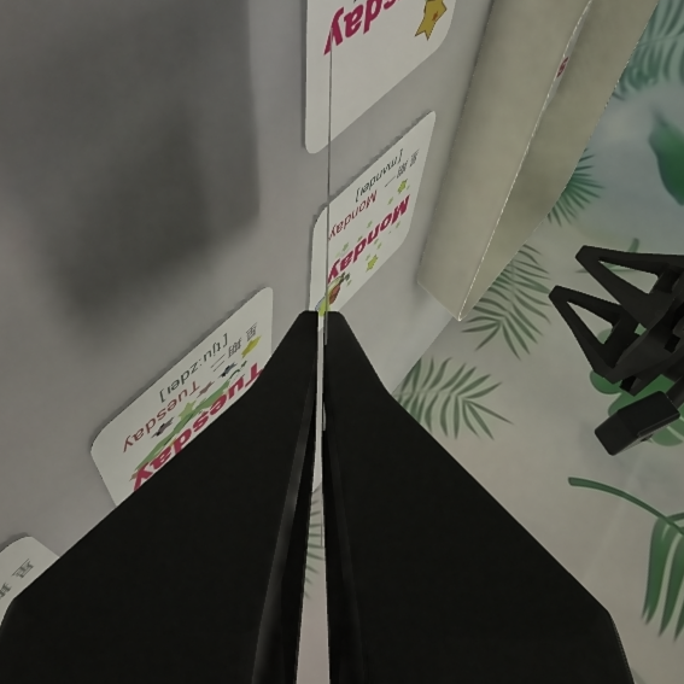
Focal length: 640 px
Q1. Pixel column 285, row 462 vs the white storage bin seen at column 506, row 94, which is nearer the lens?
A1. Pixel column 285, row 462.

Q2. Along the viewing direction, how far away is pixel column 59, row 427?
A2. 20.1 cm.

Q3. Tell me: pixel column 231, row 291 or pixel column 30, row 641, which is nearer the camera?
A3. Pixel column 30, row 641.

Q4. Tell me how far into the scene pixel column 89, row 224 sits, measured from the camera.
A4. 16.1 cm.

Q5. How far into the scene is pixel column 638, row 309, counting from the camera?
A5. 46.3 cm.

